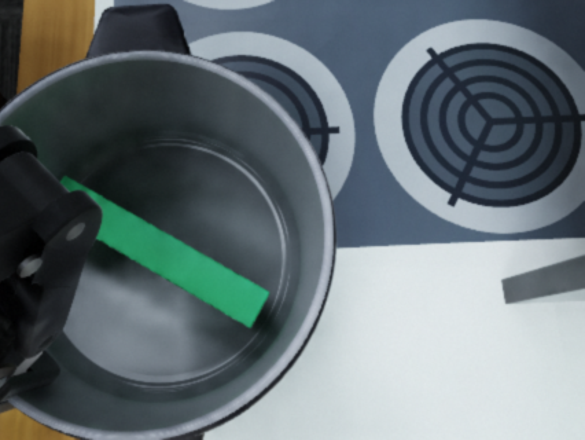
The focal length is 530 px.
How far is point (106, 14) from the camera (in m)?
0.187
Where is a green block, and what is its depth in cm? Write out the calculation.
Position in the image: (120, 231)
Endpoints: (148, 267), (167, 233)
Apparent size = sqrt((167 - 148)^2 + (267 - 233)^2) = 39 px
Physical size: about 1.4 cm
Distance from the camera = focal length * physical size / apparent size = 530 * 1.4 / 39 = 19.0 cm
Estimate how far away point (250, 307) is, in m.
0.191
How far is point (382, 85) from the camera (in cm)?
28.1
